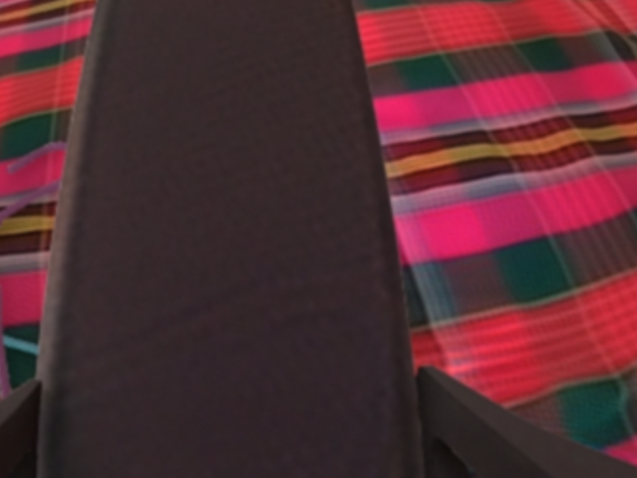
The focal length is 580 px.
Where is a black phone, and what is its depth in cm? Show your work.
Pixel: (185, 311)
Endpoints: (50, 246), (397, 246)
Span in the image = 397 - 50 = 347 px
True span: about 7.4 cm
Distance = focal length * true span / span in the image = 580 * 7.4 / 347 = 12.4 cm
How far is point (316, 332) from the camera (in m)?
0.113
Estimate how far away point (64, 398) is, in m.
0.104
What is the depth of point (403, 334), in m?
0.113
